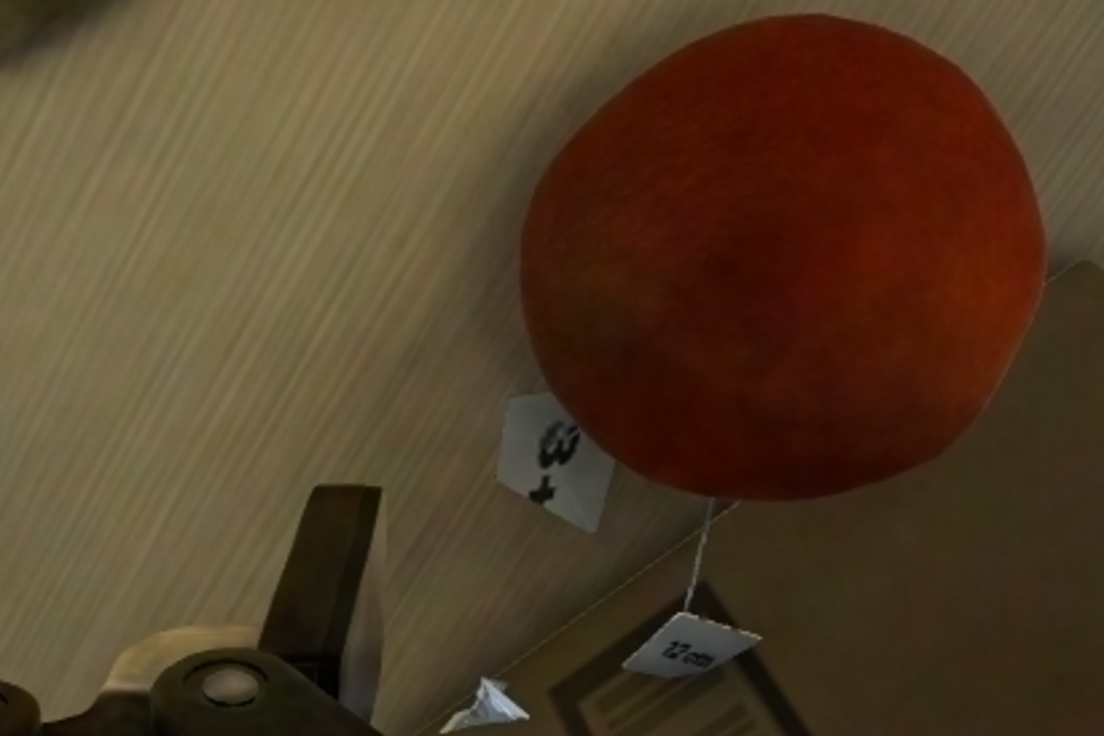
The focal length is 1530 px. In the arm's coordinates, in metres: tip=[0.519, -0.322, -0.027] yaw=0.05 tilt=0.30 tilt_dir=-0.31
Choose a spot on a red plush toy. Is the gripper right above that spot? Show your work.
Red plush toy: at (809, 283)
Going straight down, the gripper lands at: (607, 325)
Offset right in the image ≈ 0.022 m
Offset up in the image ≈ 0.012 m
Image right, in the arm's axes = (cos(yaw), sin(yaw)) = (cos(0.05), sin(0.05)) = (0.999, 0.050)
Image up, in the arm's axes = (-sin(yaw), cos(yaw)) = (-0.050, 0.999)
Move = offset right · image right + offset up · image up = 0.022 · (0.999, 0.050) + 0.012 · (-0.050, 0.999) = (0.021, 0.013) m
Target = tip + move = (0.519, -0.322) + (0.021, 0.013) = (0.540, -0.309) m
Distance to move = √(0.021² + 0.013²) = 0.025 m
Lined up (within 0.02 m)? 0.025 ≥ 0.02, so no
